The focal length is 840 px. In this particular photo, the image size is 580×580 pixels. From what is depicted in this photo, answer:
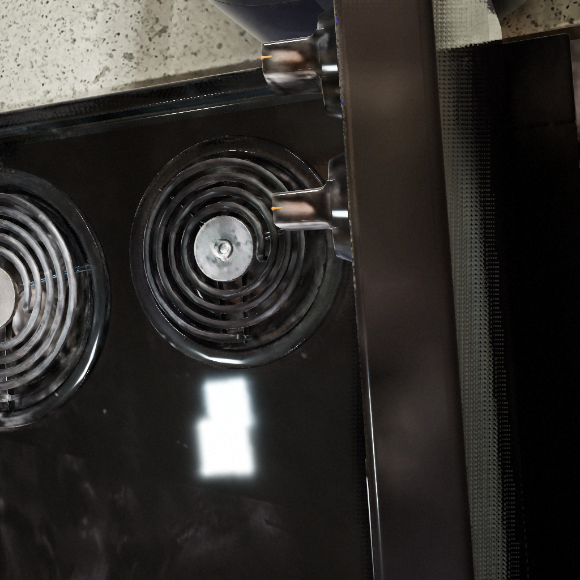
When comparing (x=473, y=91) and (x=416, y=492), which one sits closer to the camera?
(x=416, y=492)

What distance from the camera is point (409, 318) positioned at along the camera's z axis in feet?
1.12

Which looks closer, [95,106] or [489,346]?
[489,346]

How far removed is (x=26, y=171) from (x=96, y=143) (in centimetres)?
7.6

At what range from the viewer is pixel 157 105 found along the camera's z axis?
699 mm

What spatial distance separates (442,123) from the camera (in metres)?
0.34

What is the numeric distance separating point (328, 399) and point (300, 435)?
0.04 m

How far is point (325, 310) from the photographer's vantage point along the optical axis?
0.66 metres

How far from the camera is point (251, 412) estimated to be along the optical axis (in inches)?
26.95

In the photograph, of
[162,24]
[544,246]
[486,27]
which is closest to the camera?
[486,27]

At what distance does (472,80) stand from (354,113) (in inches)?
4.36

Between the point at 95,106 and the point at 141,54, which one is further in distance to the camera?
the point at 141,54

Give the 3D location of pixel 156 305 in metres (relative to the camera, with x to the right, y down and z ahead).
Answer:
(-0.112, 0.013, 0.708)

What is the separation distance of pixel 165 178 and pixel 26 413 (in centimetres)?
24.7

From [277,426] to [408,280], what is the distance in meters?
0.36

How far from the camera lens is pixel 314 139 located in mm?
663

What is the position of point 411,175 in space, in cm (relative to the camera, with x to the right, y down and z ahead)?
(4.9, -4.7, 34.2)

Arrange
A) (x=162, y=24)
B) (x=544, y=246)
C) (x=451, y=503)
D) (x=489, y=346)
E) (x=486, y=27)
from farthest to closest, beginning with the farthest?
(x=162, y=24)
(x=544, y=246)
(x=486, y=27)
(x=489, y=346)
(x=451, y=503)

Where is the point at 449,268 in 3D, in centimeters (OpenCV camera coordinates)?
(6.4, -0.9, 34.1)

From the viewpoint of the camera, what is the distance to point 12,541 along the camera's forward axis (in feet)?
2.51

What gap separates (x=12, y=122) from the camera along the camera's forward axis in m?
0.75

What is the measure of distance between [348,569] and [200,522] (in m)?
0.13

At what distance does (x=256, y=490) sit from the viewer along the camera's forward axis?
2.244 feet
